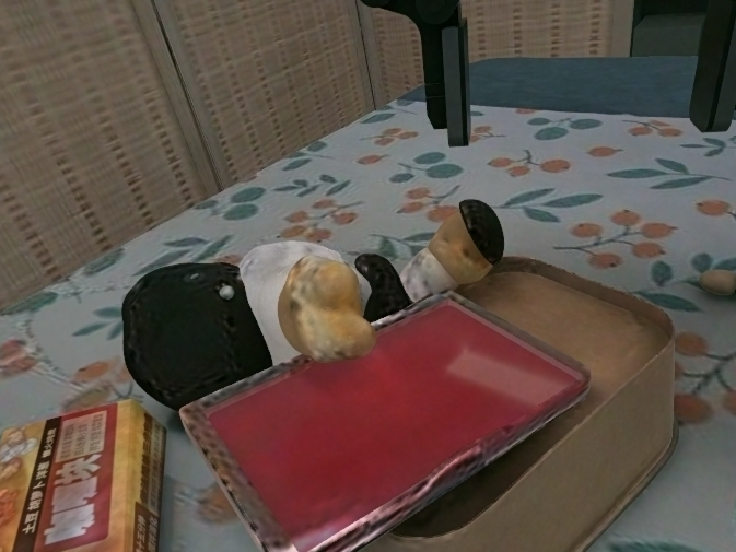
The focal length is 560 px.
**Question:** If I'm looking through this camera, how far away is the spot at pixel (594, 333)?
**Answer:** 23.3 cm

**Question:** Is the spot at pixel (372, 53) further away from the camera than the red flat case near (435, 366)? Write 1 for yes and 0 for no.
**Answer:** 1

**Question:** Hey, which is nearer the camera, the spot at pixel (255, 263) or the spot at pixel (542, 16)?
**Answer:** The spot at pixel (255, 263)

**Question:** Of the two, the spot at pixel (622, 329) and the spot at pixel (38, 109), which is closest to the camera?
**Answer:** The spot at pixel (622, 329)

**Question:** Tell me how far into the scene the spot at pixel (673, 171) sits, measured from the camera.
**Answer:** 46.1 cm

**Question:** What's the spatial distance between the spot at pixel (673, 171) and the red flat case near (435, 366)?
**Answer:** 35.8 cm

